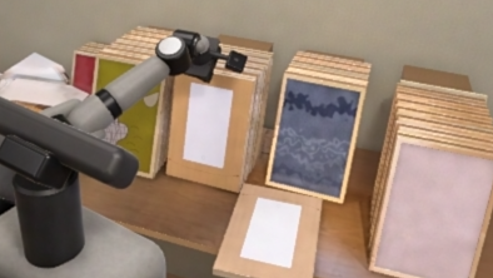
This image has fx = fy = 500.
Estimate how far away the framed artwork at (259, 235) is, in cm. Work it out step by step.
Physical size ≈ 20.7 cm
Opposite edges: (226, 229), (316, 247)
Size in pixels = √((316 - 226)² + (247 - 229)²) = 92 px
Distance = focal length · physical size / size in pixels = 500 · 20.7 / 92 = 112.5 cm
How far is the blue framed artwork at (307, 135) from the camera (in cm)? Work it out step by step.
Physical size ≈ 20.7 cm
Opposite edges: (274, 129), (353, 145)
Size in pixels = √((353 - 274)² + (145 - 129)²) = 81 px
Distance = focal length · physical size / size in pixels = 500 · 20.7 / 81 = 127.8 cm
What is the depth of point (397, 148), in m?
1.033
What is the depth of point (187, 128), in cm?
131.0
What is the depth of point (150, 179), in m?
1.344
